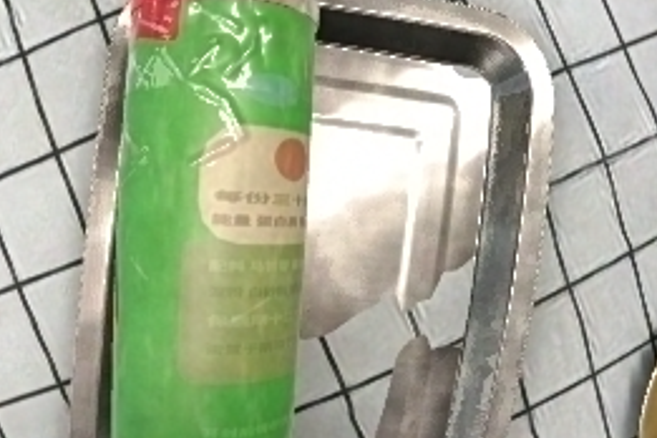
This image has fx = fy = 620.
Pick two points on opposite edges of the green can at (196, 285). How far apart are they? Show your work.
Real size ≈ 6.2 cm
Endpoints: (116, 281), (301, 292)
Apparent size = √((301 - 116)² + (292 - 281)²) = 185 px
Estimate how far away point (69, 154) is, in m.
0.25
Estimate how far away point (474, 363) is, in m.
0.25
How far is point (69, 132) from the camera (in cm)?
25.3
